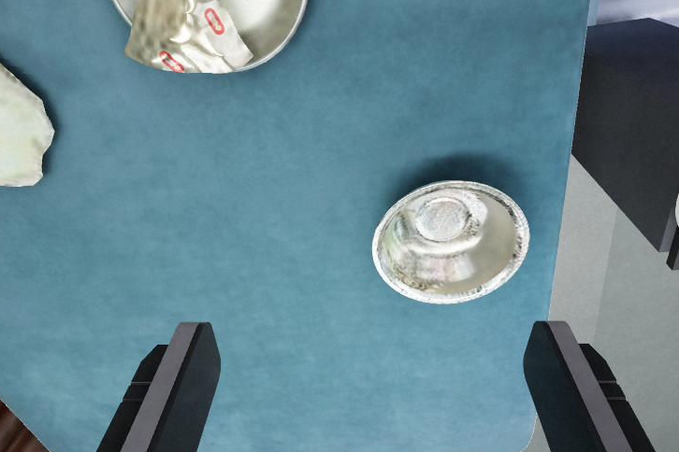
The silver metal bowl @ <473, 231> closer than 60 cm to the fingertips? yes
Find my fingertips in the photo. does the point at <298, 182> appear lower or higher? The point at <298, 182> is higher in the photo.
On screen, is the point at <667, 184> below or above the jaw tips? In the photo, the point at <667, 184> is above the jaw tips.
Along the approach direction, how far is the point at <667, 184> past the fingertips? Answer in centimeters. That'd be 25.4 cm.
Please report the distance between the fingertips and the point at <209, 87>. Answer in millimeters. I'd put it at 273 mm.
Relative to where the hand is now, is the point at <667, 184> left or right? The answer is right.
